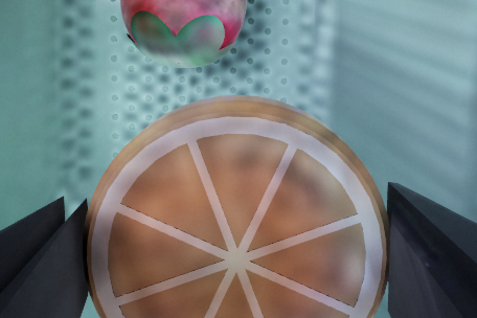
Input: Gripper-to-red strawberry alignment offset, please. Answer in inches.
Output: Left by 0.8 inches, up by 1.8 inches
Input: How far in front of the end effector tip, along its axis, is the red strawberry? Answer in inches.
Output: 2.9 inches
